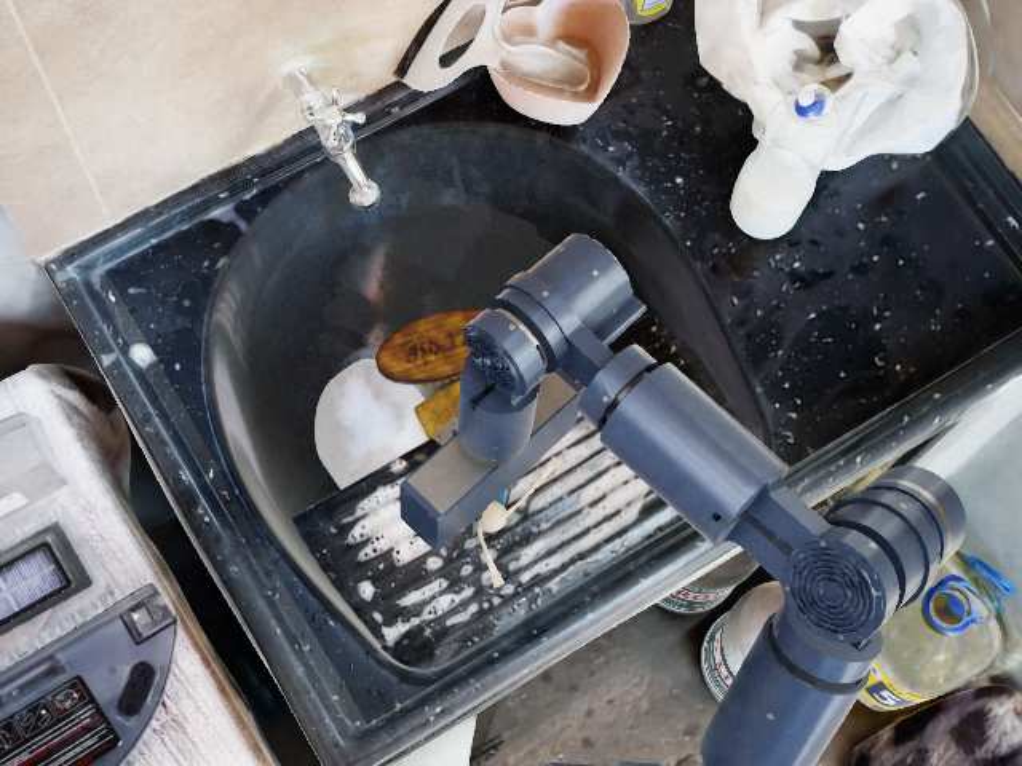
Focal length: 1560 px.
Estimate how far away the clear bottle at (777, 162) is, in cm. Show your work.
Physical span: about 5.8 cm
Edges: (754, 151), (815, 182)
Span in the image = sqrt((815 - 754)^2 + (182 - 151)^2) = 68 px
Depth = focal length * physical span / span in the image = 1560 * 5.8 / 68 = 133.1 cm
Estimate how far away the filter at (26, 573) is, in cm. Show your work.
Physical span: about 6.4 cm
Edges: (11, 545), (47, 611)
Span in the image = sqrt((47 - 11)^2 + (611 - 545)^2) = 75 px
Depth = focal length * physical span / span in the image = 1560 * 6.4 / 75 = 133.1 cm
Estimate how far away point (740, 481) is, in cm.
100.5
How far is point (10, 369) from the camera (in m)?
1.530
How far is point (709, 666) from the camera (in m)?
2.142
